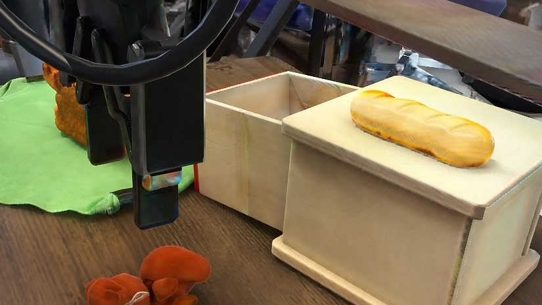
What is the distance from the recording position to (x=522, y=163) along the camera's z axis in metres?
0.39

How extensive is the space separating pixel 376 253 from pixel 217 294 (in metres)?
0.11

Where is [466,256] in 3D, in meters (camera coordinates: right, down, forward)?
(0.115, 0.061, 0.368)

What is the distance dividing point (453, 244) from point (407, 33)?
280 millimetres

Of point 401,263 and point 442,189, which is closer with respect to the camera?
point 442,189

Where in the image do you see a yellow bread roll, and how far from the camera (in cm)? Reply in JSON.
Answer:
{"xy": [394, 116], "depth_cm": 39.5}

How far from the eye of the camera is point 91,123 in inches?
14.63

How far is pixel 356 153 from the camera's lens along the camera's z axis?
0.39m

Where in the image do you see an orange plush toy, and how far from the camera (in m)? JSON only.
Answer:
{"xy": [161, 273], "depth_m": 0.392}

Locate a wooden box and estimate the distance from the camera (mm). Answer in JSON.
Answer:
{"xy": [396, 269], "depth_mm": 398}

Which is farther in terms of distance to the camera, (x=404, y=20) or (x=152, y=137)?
(x=404, y=20)

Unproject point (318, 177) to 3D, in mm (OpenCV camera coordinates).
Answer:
(32, 17, 422)

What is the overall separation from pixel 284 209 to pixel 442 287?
0.454 feet

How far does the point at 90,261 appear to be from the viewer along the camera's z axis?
0.45 m

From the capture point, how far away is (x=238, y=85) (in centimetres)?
54.8

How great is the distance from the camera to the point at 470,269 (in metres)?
0.39

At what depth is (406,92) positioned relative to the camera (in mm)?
486

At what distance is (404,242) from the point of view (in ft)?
1.27

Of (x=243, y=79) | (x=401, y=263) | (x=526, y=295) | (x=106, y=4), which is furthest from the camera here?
(x=243, y=79)

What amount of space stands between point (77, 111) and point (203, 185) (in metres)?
0.14
